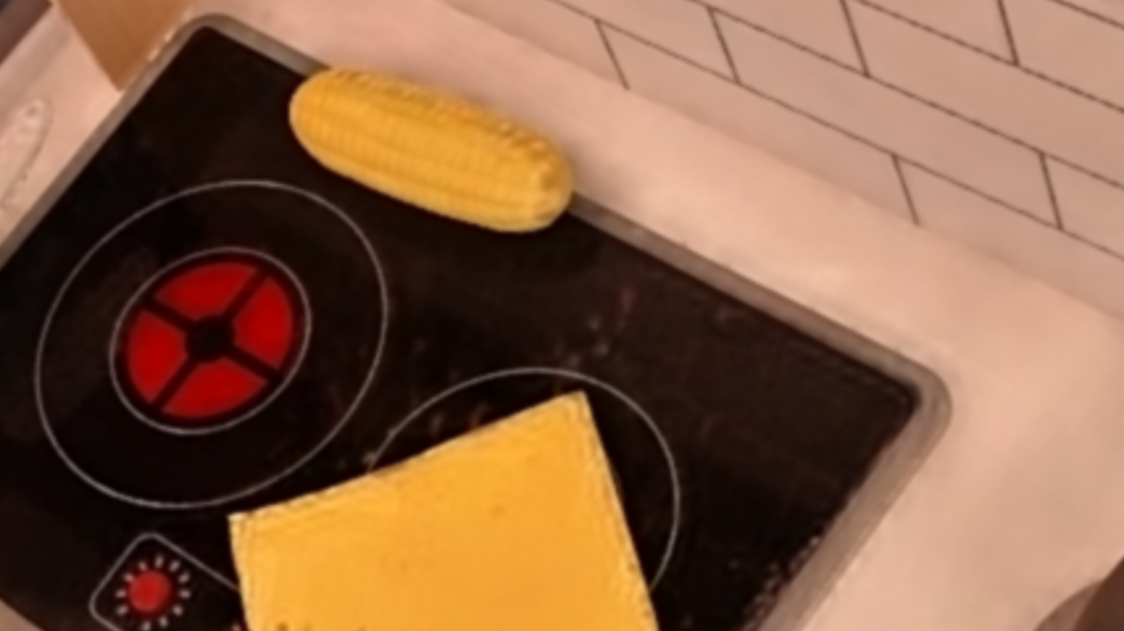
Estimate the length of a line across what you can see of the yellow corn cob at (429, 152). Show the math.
Physical size ≈ 3.3 cm
Endpoints: (411, 202), (450, 94)
Apparent size = √((450 - 411)² + (202 - 94)²) = 115 px
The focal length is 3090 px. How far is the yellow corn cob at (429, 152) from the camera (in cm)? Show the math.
Depth = focal length · physical size / apparent size = 3090 · 3.3 / 115 = 88.7 cm
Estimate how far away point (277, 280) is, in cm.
89.5
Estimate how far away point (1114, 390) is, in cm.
78.9
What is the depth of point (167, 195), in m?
0.926
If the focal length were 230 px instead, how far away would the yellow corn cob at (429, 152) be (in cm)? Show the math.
Depth = focal length · physical size / apparent size = 230 · 3.3 / 115 = 6.6 cm
